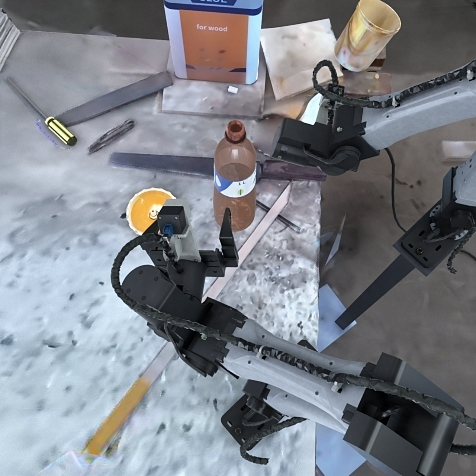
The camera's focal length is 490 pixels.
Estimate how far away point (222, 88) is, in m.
1.05
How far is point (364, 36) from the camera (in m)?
0.96
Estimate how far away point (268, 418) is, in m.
0.75
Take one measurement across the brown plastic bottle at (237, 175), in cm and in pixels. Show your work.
Real size ≈ 6.8 cm
Opposite edges: (214, 175), (255, 175)
Size in the image = 255 - 214 = 41 px
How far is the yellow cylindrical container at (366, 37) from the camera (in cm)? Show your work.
Real size ≈ 8.8 cm
Opposite edges: (345, 26), (383, 47)
Size in the image = sqrt((383 - 345)^2 + (47 - 26)^2) = 43 px
Distance from the camera = focal length * real size / size in the image = 490 * 8.8 / 43 = 100.3 cm
